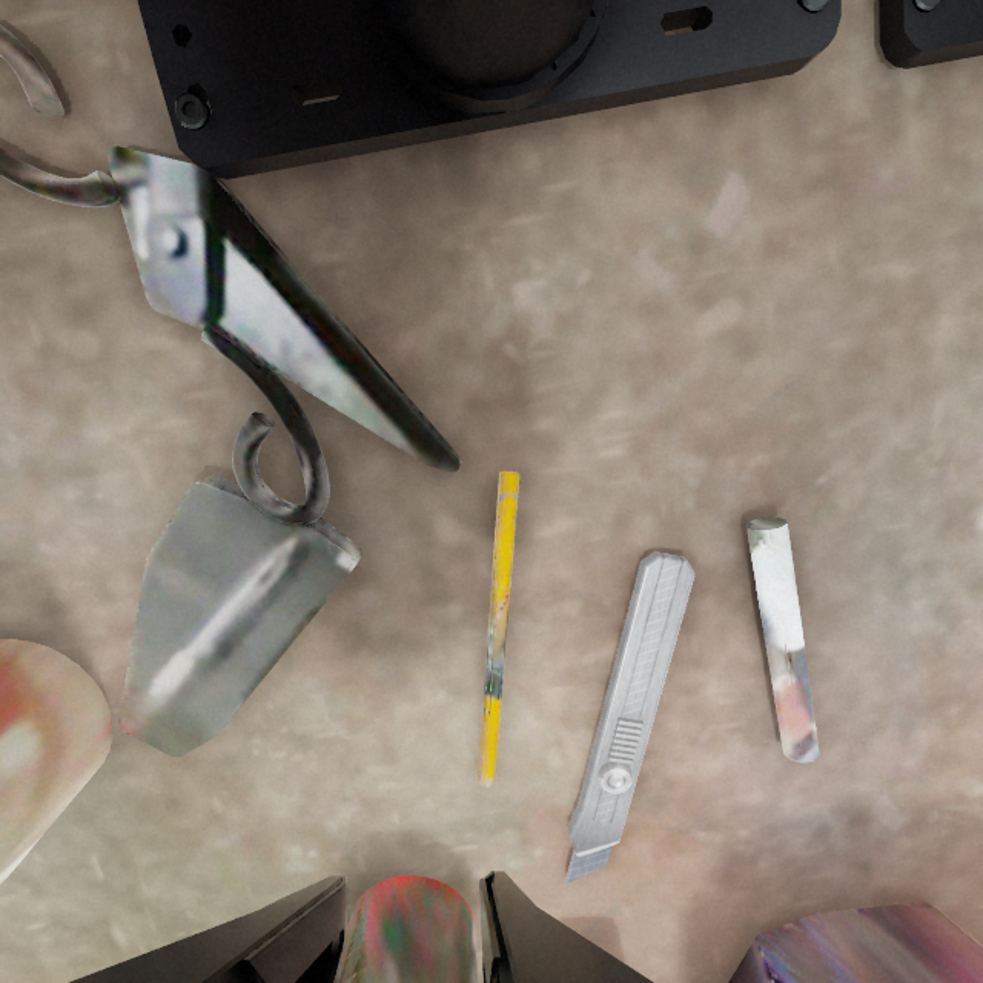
### Could you work out the distance between the scissors at (261, 330) and the yellow pencil at (499, 619) (centimeters)?
about 13.8 cm

### Quick check: width of the silver utility knife at (624, 701) (centimeters)?
about 2.1 cm

### Guess how far the silver utility knife at (624, 701) is from the lens. (in centimeters)
about 22.3 cm

